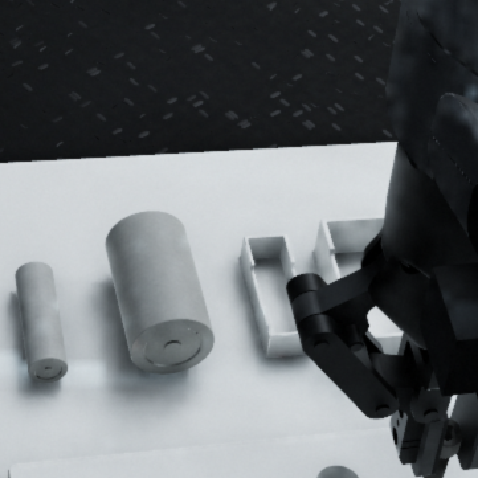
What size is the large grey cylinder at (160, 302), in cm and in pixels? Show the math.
Real size ≈ 6.6 cm
Edges: (136, 213), (179, 372)
Apparent size = √((179 - 136)² + (372 - 213)²) = 165 px
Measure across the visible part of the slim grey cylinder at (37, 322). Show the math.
Real size ≈ 1.5 cm
Edges: (21, 325), (60, 319)
Apparent size = √((60 - 21)² + (325 - 319)²) = 39 px
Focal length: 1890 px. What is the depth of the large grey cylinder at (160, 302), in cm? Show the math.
Distance = focal length · real size / apparent size = 1890 · 6.6 / 165 = 75.6 cm
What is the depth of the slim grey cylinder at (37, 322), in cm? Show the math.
Distance = focal length · real size / apparent size = 1890 · 1.5 / 39 = 72.7 cm
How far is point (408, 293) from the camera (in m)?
0.585
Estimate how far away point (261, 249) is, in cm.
78.6
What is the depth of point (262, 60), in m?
0.883
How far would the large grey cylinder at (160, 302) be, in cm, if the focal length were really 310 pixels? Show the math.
Distance = focal length · real size / apparent size = 310 · 6.6 / 165 = 12.4 cm
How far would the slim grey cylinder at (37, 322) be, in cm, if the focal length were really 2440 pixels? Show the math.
Distance = focal length · real size / apparent size = 2440 · 1.5 / 39 = 93.8 cm
